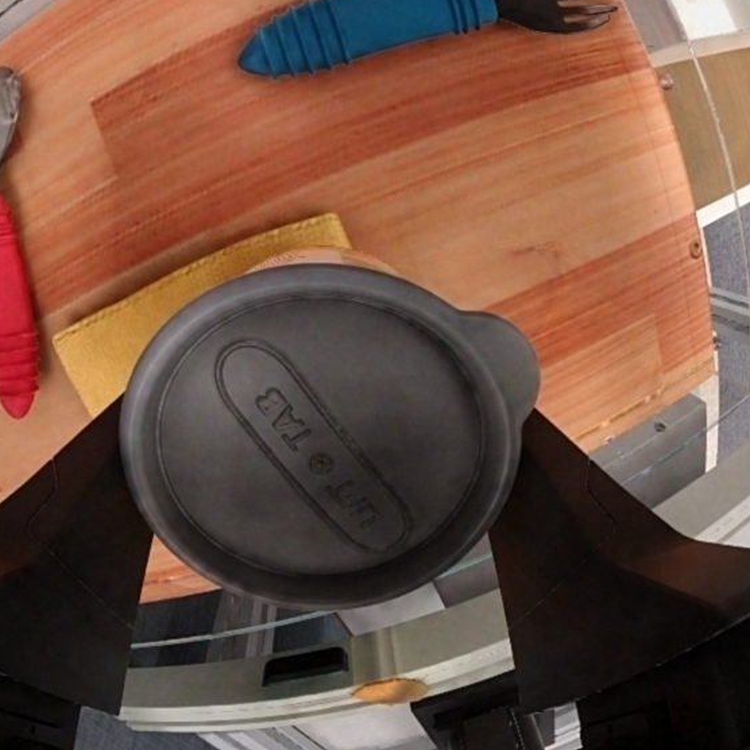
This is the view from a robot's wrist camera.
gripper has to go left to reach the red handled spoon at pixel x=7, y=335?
yes
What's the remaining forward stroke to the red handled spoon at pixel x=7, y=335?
Looks like 37 millimetres.
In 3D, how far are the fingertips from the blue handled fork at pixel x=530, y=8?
Around 144 millimetres to the blue handled fork at pixel x=530, y=8.
